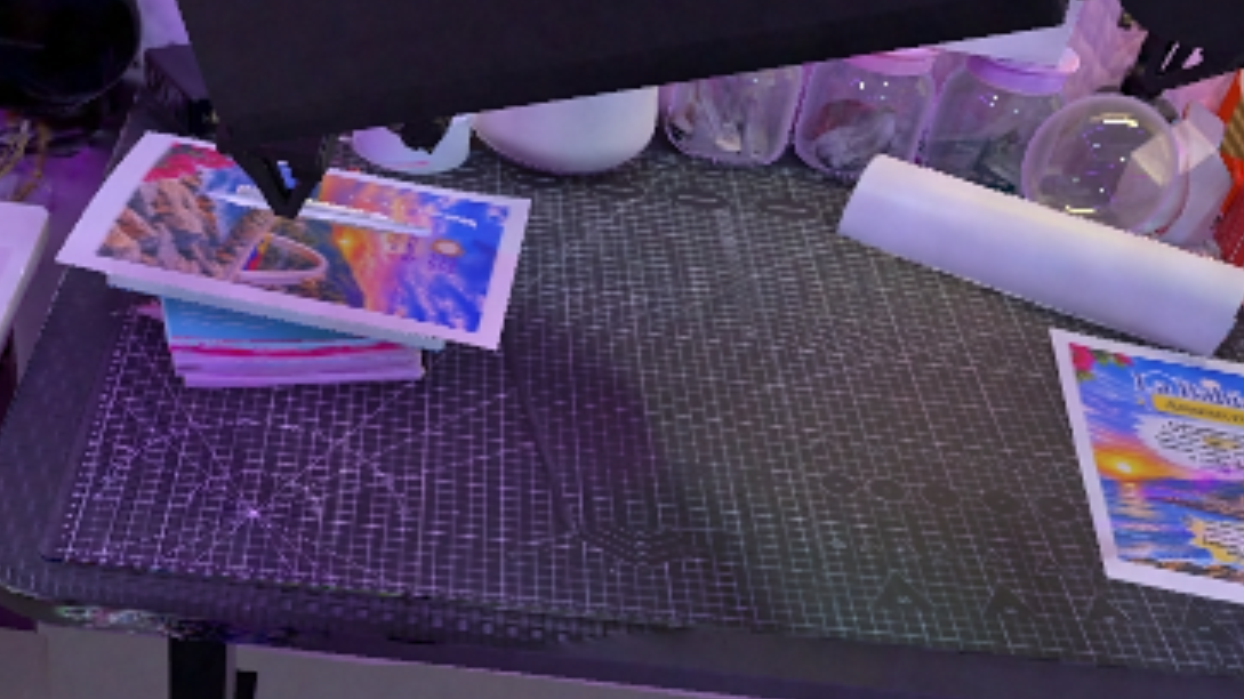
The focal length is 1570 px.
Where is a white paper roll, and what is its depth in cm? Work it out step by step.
Pixel: (1029, 258)
Edge pixels: (853, 189), (1233, 316)
Apparent size = √((1233 - 853)² + (316 - 189)²) = 401 px
True size ≈ 29.7 cm
Distance from the camera = focal length × true size / apparent size = 1570 × 29.7 / 401 = 116.3 cm
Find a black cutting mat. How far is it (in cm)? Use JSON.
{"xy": [796, 443], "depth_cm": 105.6}
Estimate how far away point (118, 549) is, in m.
0.903
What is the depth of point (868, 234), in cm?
126.6
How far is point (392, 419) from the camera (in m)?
1.025
